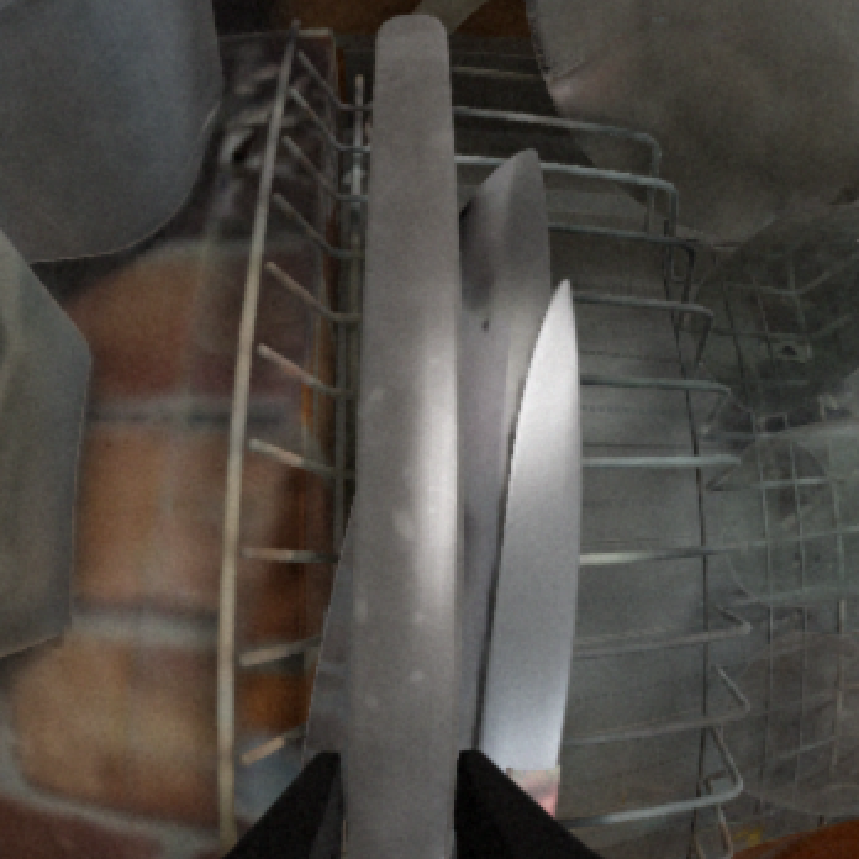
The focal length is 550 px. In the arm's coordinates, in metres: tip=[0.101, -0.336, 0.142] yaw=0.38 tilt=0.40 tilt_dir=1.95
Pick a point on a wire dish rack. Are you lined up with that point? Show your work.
Wire dish rack: pixel (655, 645)
Going straight down, the gripper lands at: (393, 705)
Gap right in the image: about 0.064 m
Gap up in the image: about 0.010 m
Image right, in the arm's axes = (cos(yaw), sin(yaw)) = (cos(0.38), sin(0.38)) = (0.929, 0.371)
Image up, in the arm's axes = (-sin(yaw), cos(yaw)) = (-0.371, 0.929)
Move = gap right * image right + gap up * image up = 0.064 * (0.929, 0.371) + 0.010 * (-0.371, 0.929) = (0.056, 0.033) m
Target = tip + move = (0.101, -0.336) + (0.056, 0.033) = (0.157, -0.303) m
Length of the move = sqrt(0.056^2 + 0.033^2) = 0.065 m
Lined up (within 0.02 m)? 0.065 >= 0.02, so no
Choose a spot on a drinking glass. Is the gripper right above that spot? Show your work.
Drinking glass: pixel (855, 712)
Going straight down, the gripper lands at: (393, 705)
Gap right in the image: about 0.142 m
Gap up in the image: about -0.028 m
Image right, in the arm's axes = (cos(yaw), sin(yaw)) = (cos(0.38), sin(0.38)) = (0.929, 0.371)
Image up, in the arm's axes = (-sin(yaw), cos(yaw)) = (-0.371, 0.929)
Move = gap right * image right + gap up * image up = 0.142 * (0.929, 0.371) + (-0.028) * (-0.371, 0.929) = (0.142, 0.027) m
Target = tip + move = (0.101, -0.336) + (0.142, 0.027) = (0.243, -0.309) m
Length of the move = sqrt(0.142^2 + 0.027^2) = 0.145 m
Lined up (within 0.02 m)? 0.145 >= 0.02, so no
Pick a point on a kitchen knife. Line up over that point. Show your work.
Kitchen knife: pixel (541, 556)
Going straight down, the gripper lands at: (393, 705)
Gap right in the image: about 0.033 m
Gap up in the image: about 0.034 m
Image right, in the arm's axes = (cos(yaw), sin(yaw)) = (cos(0.38), sin(0.38)) = (0.929, 0.371)
Image up, in the arm's axes = (-sin(yaw), cos(yaw)) = (-0.371, 0.929)
Move = gap right * image right + gap up * image up = 0.033 * (0.929, 0.371) + 0.034 * (-0.371, 0.929) = (0.018, 0.044) m
Target = tip + move = (0.101, -0.336) + (0.018, 0.044) = (0.119, -0.292) m
Length of the move = sqrt(0.018^2 + 0.044^2) = 0.048 m
Lined up before moving (within 0.02 m)? 0.048 >= 0.02, so no
